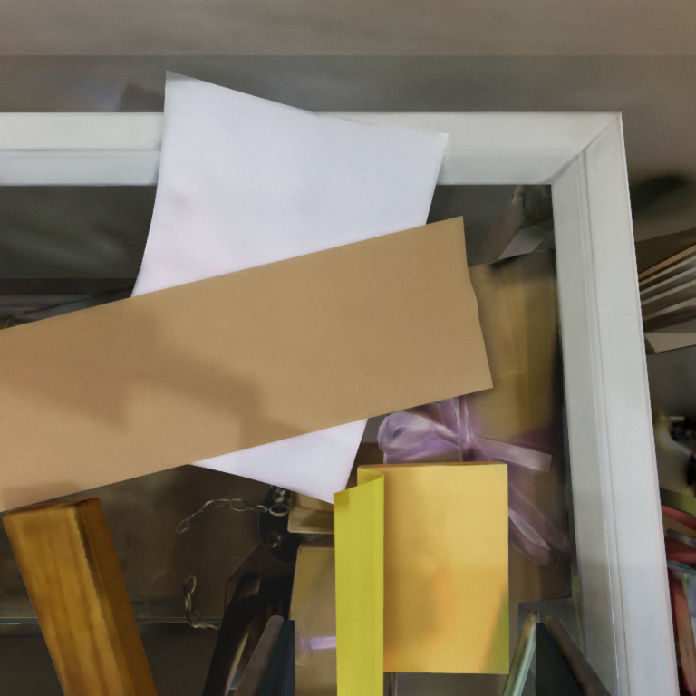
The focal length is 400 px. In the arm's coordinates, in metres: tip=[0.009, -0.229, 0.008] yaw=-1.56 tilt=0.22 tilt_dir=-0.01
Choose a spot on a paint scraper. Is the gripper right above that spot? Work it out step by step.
Paint scraper: pixel (91, 652)
Where the gripper would land: (399, 536)
Offset right in the image ≈ -0.155 m
Offset up in the image ≈ -0.052 m
Image right, in the arm's axes = (cos(yaw), sin(yaw)) = (cos(-1.56), sin(-1.56)) = (0.011, -1.000)
Image up, in the arm's axes = (-sin(yaw), cos(yaw)) = (1.000, 0.011)
Move = offset right × image right + offset up × image up = -0.155 × (0.011, -1.000) + (-0.052) × (1.000, 0.011) = (-0.054, 0.154) m
New position = tip + move = (0.009, -0.229) + (-0.054, 0.154) = (-0.045, -0.075) m
Distance to move = √((-0.054)² + 0.154²) = 0.163 m
Lined up (within 0.02 m)? 0.163 ≥ 0.02, so no
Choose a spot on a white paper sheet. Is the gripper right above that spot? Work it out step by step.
White paper sheet: pixel (251, 176)
Where the gripper would land: (399, 536)
Offset right in the image ≈ -0.089 m
Offset up in the image ≈ 0.209 m
Image right, in the arm's axes = (cos(yaw), sin(yaw)) = (cos(-1.56), sin(-1.56)) = (0.011, -1.000)
Image up, in the arm's axes = (-sin(yaw), cos(yaw)) = (1.000, 0.011)
Move = offset right × image right + offset up × image up = -0.089 × (0.011, -1.000) + 0.209 × (1.000, 0.011) = (0.208, 0.091) m
New position = tip + move = (0.009, -0.229) + (0.208, 0.091) = (0.217, -0.138) m
Distance to move = √(0.208² + 0.091²) = 0.227 m
Lined up (within 0.02 m)? 0.227 ≥ 0.02, so no
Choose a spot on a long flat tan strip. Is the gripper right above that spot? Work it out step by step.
Long flat tan strip: pixel (24, 432)
Where the gripper would land: (399, 536)
Offset right in the image ≈ -0.217 m
Offset up in the image ≈ 0.054 m
Image right, in the arm's axes = (cos(yaw), sin(yaw)) = (cos(-1.56), sin(-1.56)) = (0.011, -1.000)
Image up, in the arm's axes = (-sin(yaw), cos(yaw)) = (1.000, 0.011)
Move = offset right × image right + offset up × image up = -0.217 × (0.011, -1.000) + 0.054 × (1.000, 0.011) = (0.052, 0.218) m
New position = tip + move = (0.009, -0.229) + (0.052, 0.218) = (0.061, -0.011) m
Distance to move = √(0.052² + 0.218²) = 0.224 m
Lined up (within 0.02 m)? 0.224 ≥ 0.02, so no
